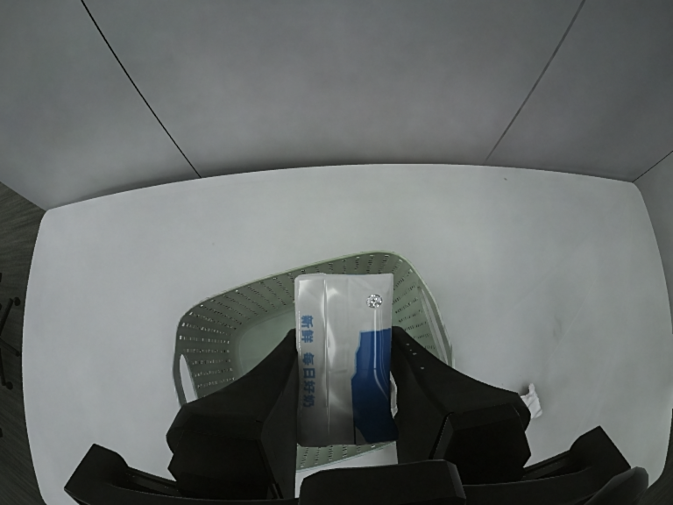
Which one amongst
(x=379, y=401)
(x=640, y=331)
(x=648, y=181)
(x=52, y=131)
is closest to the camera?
(x=379, y=401)

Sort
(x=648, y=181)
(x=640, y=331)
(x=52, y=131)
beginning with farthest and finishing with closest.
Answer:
(x=648, y=181), (x=640, y=331), (x=52, y=131)

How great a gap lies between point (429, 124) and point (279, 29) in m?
0.19

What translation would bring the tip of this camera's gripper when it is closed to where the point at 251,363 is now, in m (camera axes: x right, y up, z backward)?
(-0.093, -0.077, -0.163)

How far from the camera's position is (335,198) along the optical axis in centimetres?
34.3

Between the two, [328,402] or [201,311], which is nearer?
[328,402]

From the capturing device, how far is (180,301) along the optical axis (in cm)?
31.0

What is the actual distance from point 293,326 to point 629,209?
1.950 feet

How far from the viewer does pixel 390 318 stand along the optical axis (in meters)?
0.10

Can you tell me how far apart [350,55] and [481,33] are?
0.11 meters

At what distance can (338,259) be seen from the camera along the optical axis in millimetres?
222

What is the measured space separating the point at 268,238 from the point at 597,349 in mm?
464

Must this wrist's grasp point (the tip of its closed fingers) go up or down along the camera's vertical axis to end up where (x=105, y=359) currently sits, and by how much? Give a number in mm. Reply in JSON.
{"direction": "down", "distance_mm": 103}

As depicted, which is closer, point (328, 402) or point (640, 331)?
point (328, 402)

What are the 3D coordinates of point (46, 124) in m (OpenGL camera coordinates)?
(-0.361, 0.159, -0.207)

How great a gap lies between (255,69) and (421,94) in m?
0.16

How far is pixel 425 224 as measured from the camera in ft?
1.08

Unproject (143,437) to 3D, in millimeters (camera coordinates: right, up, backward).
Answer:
(-242, -231, -256)

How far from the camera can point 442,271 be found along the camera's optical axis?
312 millimetres

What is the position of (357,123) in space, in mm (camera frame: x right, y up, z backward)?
(22, 138, -290)

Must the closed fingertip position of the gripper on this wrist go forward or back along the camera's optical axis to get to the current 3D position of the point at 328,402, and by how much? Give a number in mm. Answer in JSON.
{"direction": "back", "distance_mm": 30}

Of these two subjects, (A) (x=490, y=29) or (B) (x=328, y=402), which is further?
(A) (x=490, y=29)

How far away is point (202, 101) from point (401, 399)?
11.79 inches

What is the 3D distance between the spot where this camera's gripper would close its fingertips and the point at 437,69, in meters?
0.24

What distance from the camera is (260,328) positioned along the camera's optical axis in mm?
295

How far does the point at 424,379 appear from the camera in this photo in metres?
0.07

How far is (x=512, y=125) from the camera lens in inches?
10.83
